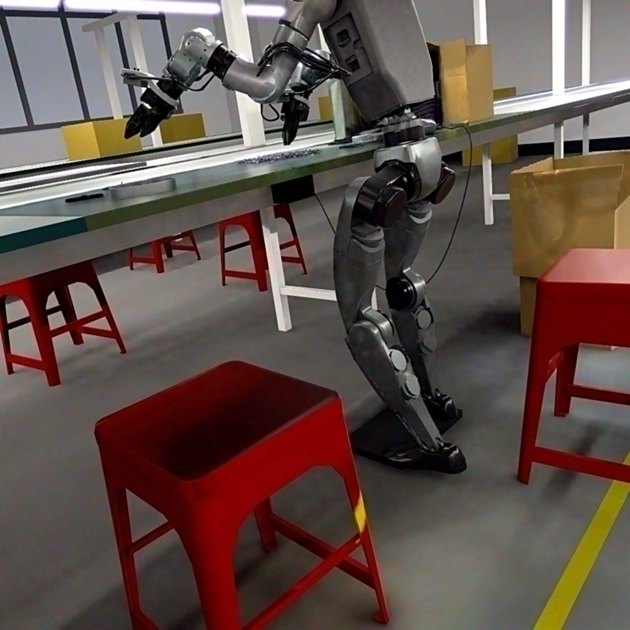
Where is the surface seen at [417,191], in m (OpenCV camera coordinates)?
(0.214, -0.259, 1.265)

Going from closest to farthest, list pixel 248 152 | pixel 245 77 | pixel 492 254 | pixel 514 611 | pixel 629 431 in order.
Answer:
pixel 514 611 < pixel 245 77 < pixel 629 431 < pixel 248 152 < pixel 492 254

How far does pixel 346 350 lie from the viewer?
2.213 metres

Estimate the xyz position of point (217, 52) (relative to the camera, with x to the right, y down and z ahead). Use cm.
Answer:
(-18.5, -49.9, 115.1)

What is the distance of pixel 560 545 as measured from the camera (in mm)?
1154

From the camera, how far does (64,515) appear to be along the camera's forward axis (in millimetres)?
1464

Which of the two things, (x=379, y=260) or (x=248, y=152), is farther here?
(x=248, y=152)

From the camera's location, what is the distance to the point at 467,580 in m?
1.102

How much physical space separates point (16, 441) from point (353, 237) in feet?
4.252

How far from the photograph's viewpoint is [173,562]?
125.4 centimetres

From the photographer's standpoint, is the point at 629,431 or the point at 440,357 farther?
the point at 440,357

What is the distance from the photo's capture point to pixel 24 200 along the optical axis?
4.456 feet

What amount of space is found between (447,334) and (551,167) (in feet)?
2.337

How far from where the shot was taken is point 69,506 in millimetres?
1496

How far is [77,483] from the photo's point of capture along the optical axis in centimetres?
159.5

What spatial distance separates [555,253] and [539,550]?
3.477ft

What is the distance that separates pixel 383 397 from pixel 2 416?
1411 millimetres

